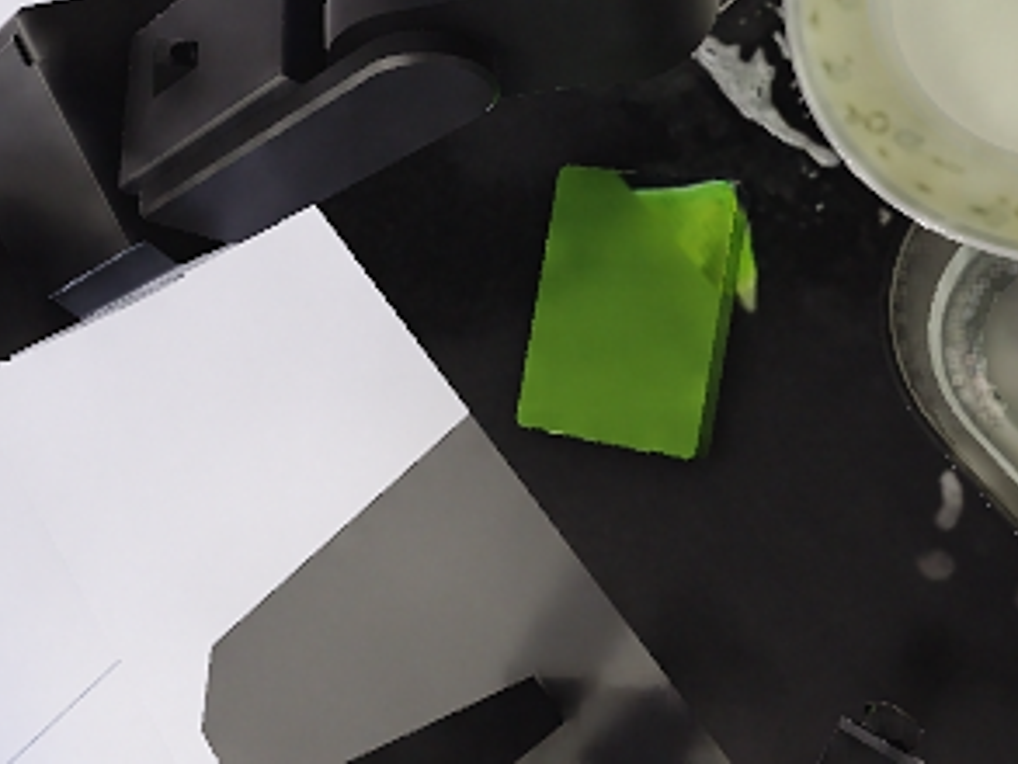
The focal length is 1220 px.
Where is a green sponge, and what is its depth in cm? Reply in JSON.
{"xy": [651, 380], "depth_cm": 48.4}
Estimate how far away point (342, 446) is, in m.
1.524
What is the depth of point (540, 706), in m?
1.096
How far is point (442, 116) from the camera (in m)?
0.357
